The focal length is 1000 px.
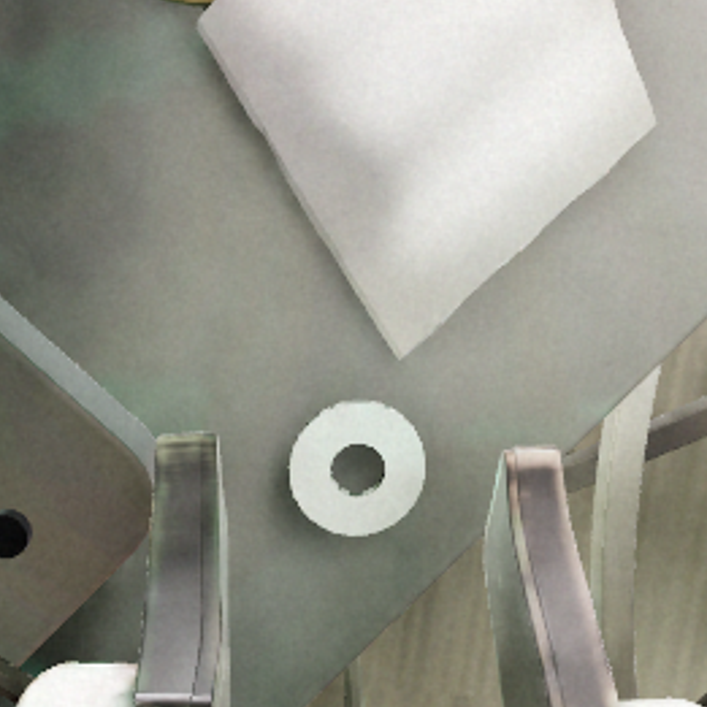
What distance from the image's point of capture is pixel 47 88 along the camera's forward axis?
0.135 metres

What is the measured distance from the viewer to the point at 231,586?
0.149 m

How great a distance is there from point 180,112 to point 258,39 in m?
0.015

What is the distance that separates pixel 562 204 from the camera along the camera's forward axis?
0.454 ft

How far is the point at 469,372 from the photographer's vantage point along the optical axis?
5.69 inches

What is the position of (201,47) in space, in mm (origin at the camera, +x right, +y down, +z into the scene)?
(-20, -41, 135)

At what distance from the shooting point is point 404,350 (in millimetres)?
142

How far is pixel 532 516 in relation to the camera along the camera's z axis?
0.108 m

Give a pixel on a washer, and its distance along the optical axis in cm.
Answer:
[307, 483], 14.3 cm

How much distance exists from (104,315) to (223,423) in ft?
0.075

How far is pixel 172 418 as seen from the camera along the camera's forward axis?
0.144 m

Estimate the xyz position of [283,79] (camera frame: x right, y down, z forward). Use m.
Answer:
(-0.009, -0.036, 0.133)

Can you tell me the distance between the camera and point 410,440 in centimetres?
14.3
